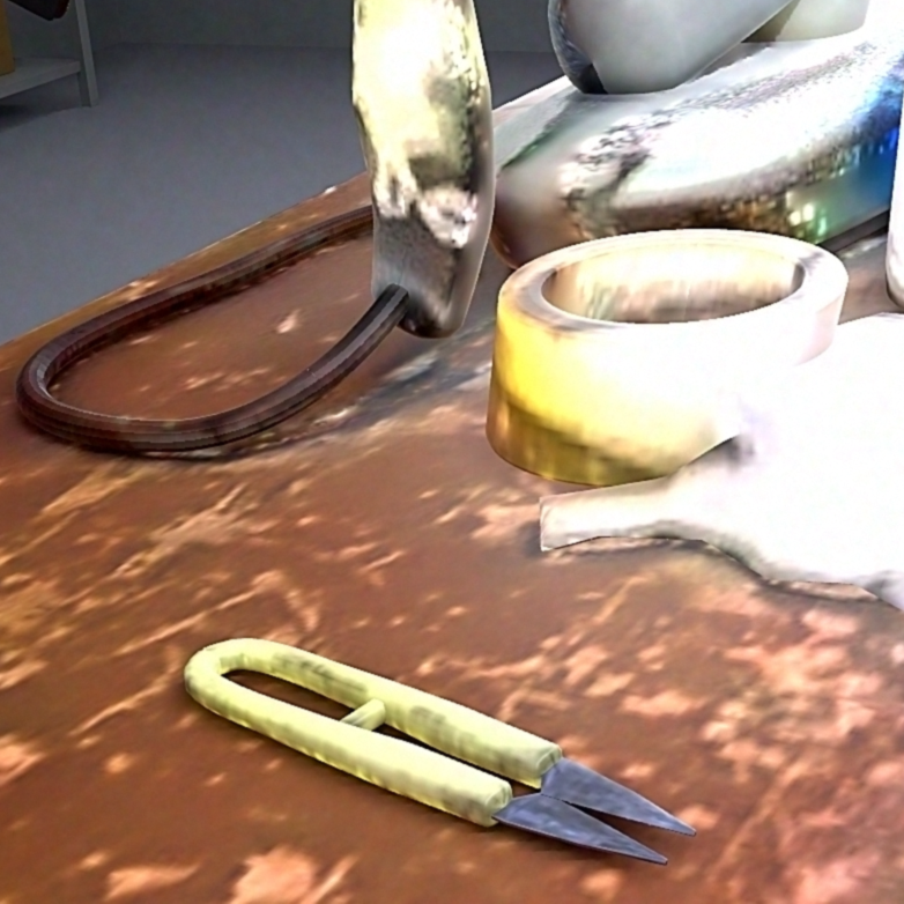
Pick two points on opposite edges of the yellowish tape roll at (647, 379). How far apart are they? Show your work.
Actual size ≈ 6.7 cm
Opposite edges: (493, 342), (787, 369)
Size in the image = √((787 − 493)² + (369 − 342)²) = 295 px
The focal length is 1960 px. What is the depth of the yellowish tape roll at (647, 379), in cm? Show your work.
Distance from the camera = focal length × actual size ÷ size in the image = 1960 × 6.7 ÷ 295 = 44.5 cm
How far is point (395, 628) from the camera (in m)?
0.375
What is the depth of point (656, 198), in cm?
51.7
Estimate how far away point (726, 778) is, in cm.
31.6
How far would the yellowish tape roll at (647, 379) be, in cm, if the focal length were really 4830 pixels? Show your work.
Distance from the camera = focal length × actual size ÷ size in the image = 4830 × 6.7 ÷ 295 = 109.7 cm
